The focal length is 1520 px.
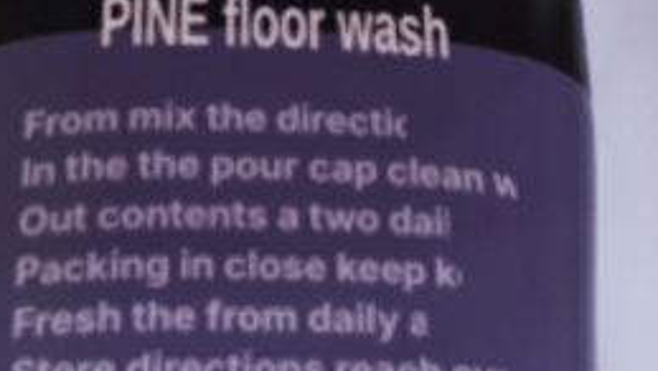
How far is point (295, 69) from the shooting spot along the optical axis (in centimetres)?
14.8

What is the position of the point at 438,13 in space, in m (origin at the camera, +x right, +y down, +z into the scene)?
(0.011, -0.017, 0.154)

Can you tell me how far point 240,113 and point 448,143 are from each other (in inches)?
0.81

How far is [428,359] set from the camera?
14.1 centimetres

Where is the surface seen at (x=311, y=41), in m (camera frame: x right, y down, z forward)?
(-0.002, -0.014, 0.149)

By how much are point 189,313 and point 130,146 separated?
0.057 feet

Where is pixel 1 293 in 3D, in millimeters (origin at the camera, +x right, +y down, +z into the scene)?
(-30, 10, 142)

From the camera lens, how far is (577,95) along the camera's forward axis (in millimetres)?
160

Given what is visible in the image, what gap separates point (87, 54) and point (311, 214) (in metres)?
0.027

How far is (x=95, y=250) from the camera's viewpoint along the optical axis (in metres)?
0.141

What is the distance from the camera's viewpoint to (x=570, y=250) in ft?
0.499

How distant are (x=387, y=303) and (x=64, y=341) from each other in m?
0.030

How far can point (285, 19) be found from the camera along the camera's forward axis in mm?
150

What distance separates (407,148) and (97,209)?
0.030 m

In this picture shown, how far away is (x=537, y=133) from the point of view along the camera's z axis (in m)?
0.153

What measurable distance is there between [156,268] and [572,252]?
42mm

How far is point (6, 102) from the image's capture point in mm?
148

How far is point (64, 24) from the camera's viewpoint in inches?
5.90
